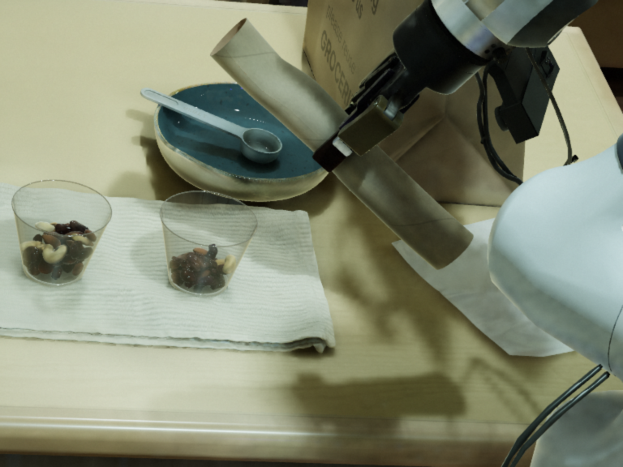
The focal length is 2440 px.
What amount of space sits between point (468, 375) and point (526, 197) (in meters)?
0.598

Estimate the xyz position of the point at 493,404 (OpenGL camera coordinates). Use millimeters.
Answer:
(160, -150, -2146)

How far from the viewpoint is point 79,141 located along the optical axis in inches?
94.14

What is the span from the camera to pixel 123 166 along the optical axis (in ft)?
7.765

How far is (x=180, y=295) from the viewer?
2189mm

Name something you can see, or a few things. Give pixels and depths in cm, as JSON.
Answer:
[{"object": "measuring spoon", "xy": [264, 141], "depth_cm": 242.1}, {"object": "clear plastic cup", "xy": [80, 206], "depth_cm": 219.4}, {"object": "cardboard tube", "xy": [273, 94], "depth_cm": 209.1}]

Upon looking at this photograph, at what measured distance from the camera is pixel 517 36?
1900mm

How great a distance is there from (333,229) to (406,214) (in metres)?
0.218

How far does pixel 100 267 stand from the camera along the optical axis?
86.83 inches

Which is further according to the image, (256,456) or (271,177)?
(271,177)

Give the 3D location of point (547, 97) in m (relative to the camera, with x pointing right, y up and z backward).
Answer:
(0.201, 0.116, -2.079)

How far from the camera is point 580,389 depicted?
2.187 metres

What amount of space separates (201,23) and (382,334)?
56.2 cm

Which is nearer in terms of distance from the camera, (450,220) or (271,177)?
(450,220)

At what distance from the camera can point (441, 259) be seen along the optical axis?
84.37 inches

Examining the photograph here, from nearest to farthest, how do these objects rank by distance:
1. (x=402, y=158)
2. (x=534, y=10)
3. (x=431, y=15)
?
1. (x=534, y=10)
2. (x=431, y=15)
3. (x=402, y=158)

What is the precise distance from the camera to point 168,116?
7.934ft

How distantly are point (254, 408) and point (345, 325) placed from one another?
16.2 centimetres
